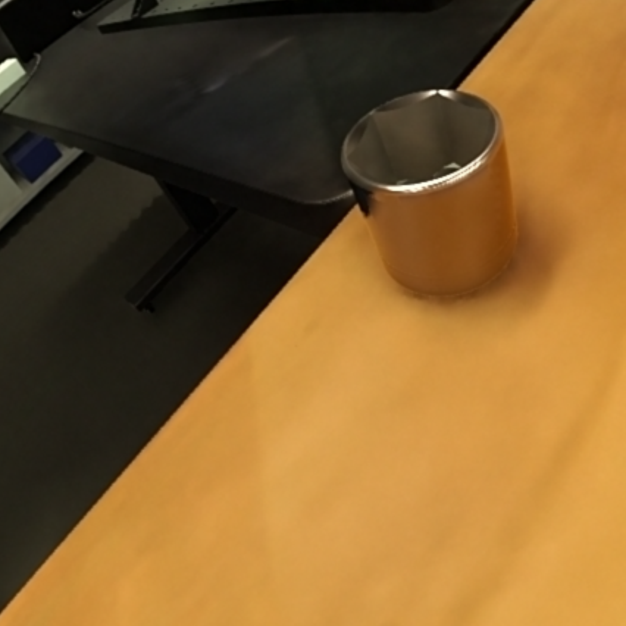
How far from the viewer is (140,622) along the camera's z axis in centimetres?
7.5

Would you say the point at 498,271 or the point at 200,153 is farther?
the point at 200,153

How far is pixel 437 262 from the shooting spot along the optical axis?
8.3 centimetres

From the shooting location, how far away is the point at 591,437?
0.068 metres

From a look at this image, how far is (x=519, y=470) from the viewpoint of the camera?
0.230 feet

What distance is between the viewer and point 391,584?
6.8 cm

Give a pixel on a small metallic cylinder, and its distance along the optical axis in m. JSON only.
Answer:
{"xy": [428, 191], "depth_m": 0.071}

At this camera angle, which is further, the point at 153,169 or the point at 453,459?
the point at 153,169

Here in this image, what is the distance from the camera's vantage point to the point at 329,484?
0.264ft

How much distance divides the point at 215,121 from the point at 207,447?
0.635 ft

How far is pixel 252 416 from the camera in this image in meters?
0.093

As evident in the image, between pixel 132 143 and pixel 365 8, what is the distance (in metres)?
0.155

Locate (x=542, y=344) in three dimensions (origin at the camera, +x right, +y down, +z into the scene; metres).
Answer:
(0.038, 0.006, 0.080)

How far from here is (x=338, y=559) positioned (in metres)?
0.072

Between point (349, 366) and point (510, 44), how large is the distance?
0.113m

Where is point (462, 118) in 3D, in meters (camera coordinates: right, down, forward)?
(0.026, -0.034, 0.083)

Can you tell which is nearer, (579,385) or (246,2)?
(579,385)

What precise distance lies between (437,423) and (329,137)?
0.146 metres
